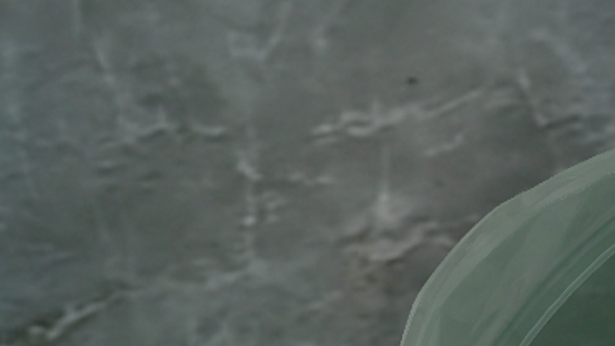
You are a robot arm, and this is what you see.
**How far off is pixel (157,225) from whoever took this picture? Measure in cm.**
Seen from the camera, pixel (157,225) lies at a depth of 20.8cm.

**Range to pixel (507,37)? Measure in cm.**
The camera depth at pixel (507,37) is 20.8cm.

**Compute the depth of pixel (220,150) in camera coordinates. Measure in cm.**
From the viewpoint of this photo, pixel (220,150) is 20.8cm away.

**For the log: distance between pixel (389,242) and pixel (220,150)? Measure in cm.**
distance from pixel (389,242) to pixel (220,150) is roughly 2.9cm

